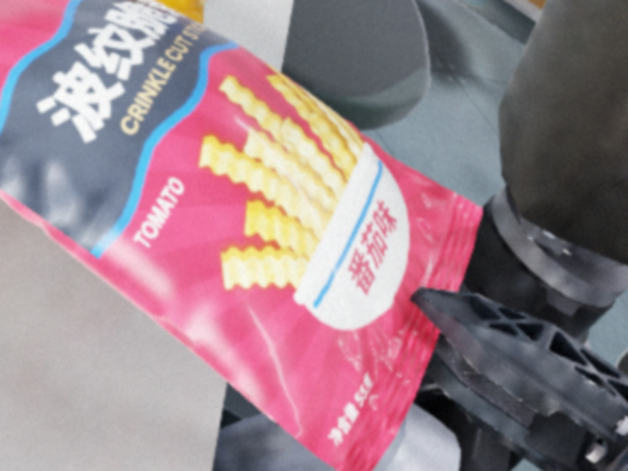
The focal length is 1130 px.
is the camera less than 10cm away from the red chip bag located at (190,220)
nope
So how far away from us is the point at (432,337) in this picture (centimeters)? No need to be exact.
35cm
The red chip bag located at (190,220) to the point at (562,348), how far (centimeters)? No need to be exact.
12cm
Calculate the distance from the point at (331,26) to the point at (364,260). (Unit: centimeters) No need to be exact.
135cm
